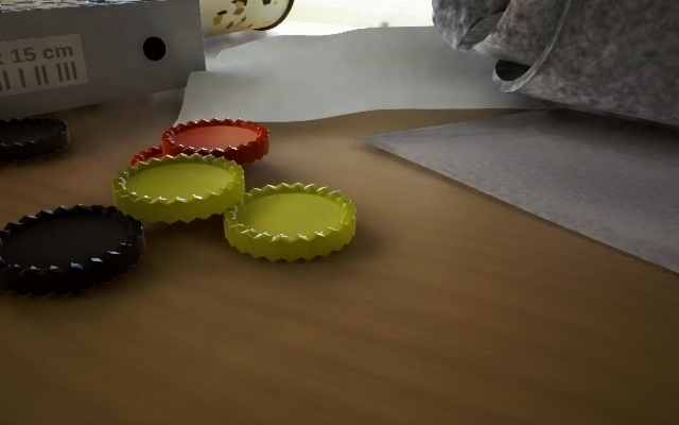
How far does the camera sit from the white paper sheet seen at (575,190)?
approximately 6.5 in

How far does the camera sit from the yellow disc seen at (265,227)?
approximately 5.4 in

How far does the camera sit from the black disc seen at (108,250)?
approximately 4.9 in

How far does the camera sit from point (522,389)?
approximately 3.8 in

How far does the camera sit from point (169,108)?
approximately 9.6 in

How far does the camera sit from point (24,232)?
approximately 5.2 in

